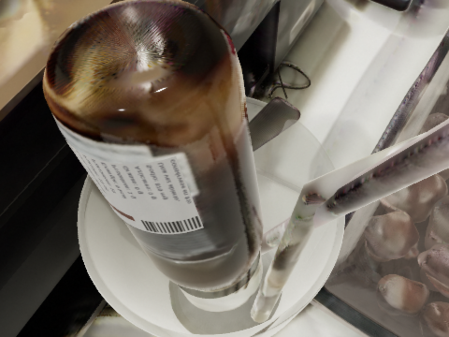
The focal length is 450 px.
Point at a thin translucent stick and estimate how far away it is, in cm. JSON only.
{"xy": [261, 309], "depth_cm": 21.9}
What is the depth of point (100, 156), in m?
0.10
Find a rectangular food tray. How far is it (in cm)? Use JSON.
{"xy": [417, 89], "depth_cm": 30.4}
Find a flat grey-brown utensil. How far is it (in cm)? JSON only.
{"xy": [267, 122], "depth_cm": 16.8}
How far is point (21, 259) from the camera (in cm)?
15.0
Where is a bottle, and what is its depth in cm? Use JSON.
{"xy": [149, 137], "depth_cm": 9.9}
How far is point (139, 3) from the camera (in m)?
0.12
